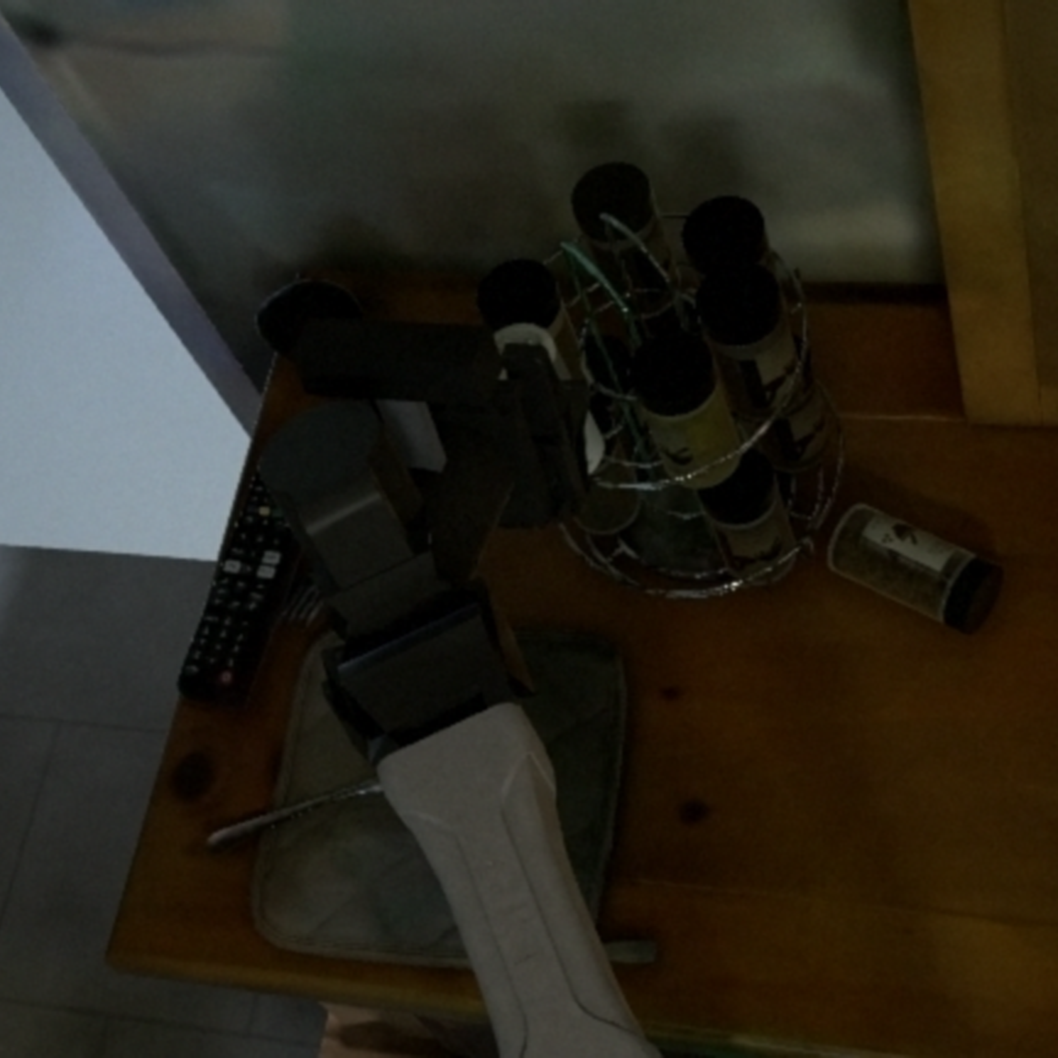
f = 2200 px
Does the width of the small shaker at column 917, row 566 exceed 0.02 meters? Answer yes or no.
yes

